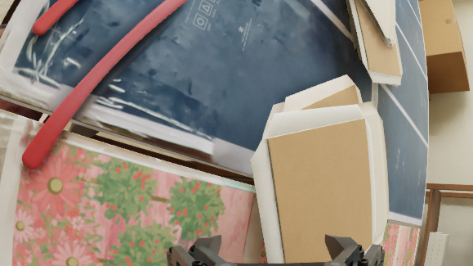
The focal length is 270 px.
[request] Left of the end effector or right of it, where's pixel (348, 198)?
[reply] right
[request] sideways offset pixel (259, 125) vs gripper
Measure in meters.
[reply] left 0.013 meters
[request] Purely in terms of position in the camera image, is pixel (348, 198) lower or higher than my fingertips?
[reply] higher
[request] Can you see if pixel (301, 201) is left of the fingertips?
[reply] no
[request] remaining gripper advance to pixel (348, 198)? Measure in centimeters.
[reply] approximately 7.0 centimeters
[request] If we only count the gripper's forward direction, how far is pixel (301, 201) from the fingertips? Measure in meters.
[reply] approximately 0.010 meters
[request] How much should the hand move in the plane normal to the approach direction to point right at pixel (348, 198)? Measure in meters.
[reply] right 0.089 meters and up 0.022 meters
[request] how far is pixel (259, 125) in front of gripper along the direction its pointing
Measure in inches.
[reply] approximately 1.8 inches
